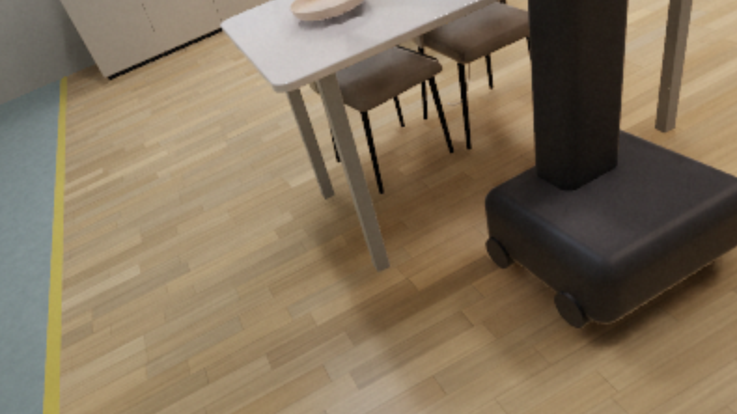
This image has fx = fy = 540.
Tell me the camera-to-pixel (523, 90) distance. About 2.46 m.
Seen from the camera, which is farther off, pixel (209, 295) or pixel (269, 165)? Pixel (269, 165).
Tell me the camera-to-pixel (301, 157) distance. Pixel (301, 157) sits about 2.47 m away.
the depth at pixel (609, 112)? The depth is 1.39 m.
